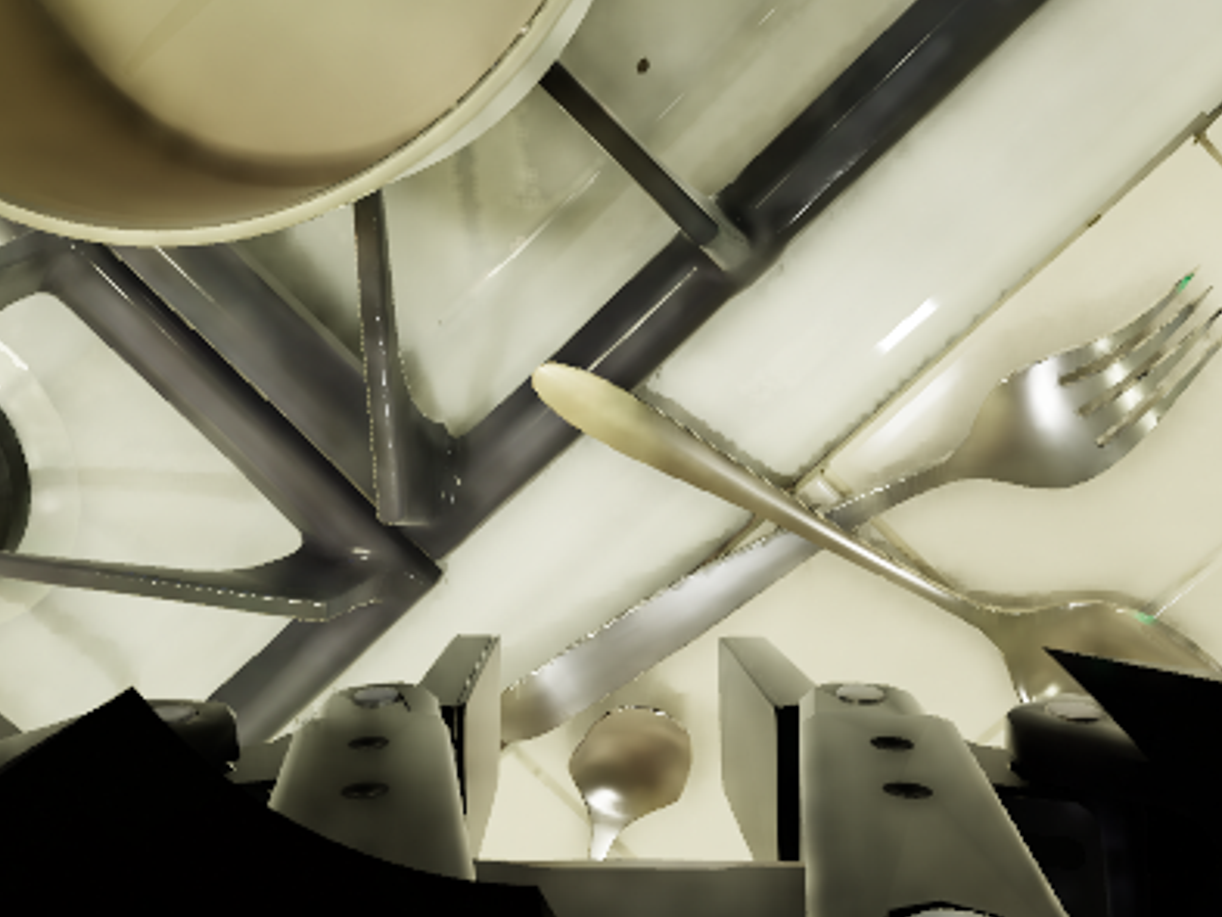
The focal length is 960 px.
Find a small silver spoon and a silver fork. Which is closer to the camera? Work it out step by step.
Small silver spoon: at (626, 787), depth ≈ 25.4 cm
Silver fork: at (1043, 421), depth ≈ 21.0 cm
Depths: 21.0 < 25.4
Closer: silver fork
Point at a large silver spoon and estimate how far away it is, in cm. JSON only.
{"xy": [707, 464], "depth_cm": 23.1}
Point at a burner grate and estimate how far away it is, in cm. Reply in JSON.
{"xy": [346, 570], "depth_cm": 24.8}
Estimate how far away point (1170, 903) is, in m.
0.09
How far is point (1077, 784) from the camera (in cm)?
8.2
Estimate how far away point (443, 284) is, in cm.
27.3
